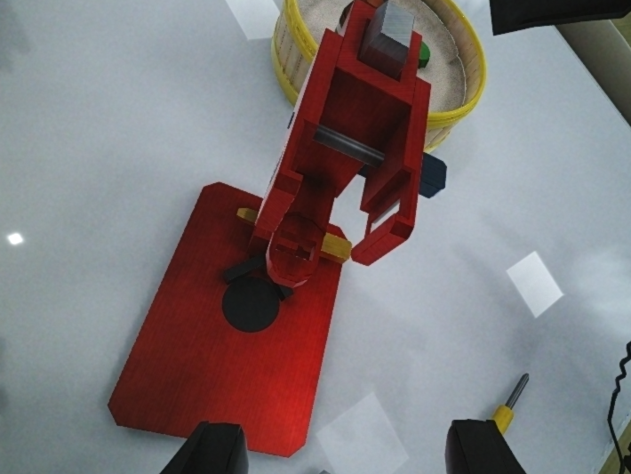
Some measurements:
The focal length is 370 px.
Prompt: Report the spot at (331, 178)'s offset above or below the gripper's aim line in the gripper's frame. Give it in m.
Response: 0.067 m up

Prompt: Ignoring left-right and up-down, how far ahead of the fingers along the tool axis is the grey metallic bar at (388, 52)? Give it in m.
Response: 0.050 m

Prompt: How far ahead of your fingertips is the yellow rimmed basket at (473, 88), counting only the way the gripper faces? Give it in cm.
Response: 33.2 cm

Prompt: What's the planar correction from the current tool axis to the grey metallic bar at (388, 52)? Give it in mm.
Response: 14 mm to the right, then 115 mm up

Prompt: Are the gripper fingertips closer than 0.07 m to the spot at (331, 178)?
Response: no

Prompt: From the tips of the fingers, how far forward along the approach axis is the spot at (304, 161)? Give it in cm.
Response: 8.2 cm

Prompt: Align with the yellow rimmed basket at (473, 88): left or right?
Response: right

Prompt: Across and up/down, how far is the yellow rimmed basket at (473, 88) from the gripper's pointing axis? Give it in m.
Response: 0.136 m to the right, then 0.116 m up

